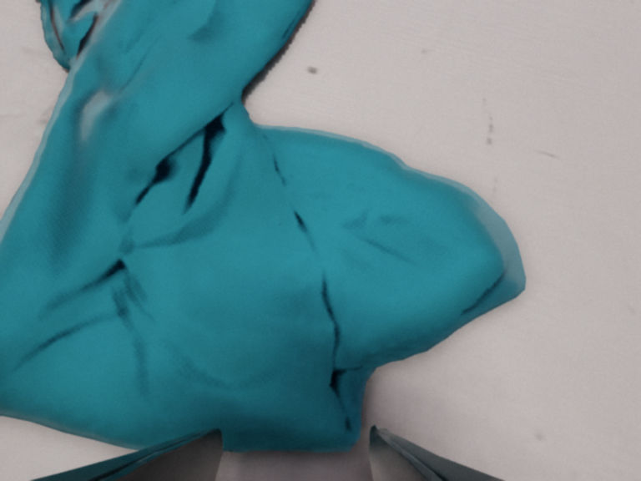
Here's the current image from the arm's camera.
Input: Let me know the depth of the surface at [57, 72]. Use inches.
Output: 7.4 in
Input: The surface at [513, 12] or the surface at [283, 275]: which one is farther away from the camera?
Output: The surface at [513, 12]
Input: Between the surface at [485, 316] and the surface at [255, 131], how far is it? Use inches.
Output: 5.9 in
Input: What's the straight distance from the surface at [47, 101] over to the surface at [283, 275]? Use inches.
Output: 7.1 in
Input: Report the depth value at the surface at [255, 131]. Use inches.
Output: 6.6 in
